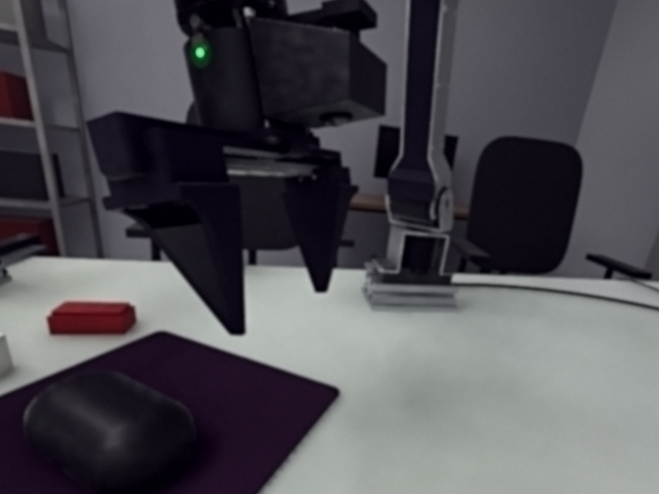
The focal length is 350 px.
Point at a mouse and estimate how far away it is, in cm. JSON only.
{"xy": [102, 426], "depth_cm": 18.9}
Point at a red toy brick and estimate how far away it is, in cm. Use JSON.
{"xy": [118, 315], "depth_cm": 34.3}
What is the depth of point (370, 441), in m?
0.25
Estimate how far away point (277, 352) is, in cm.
35.1
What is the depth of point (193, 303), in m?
0.44
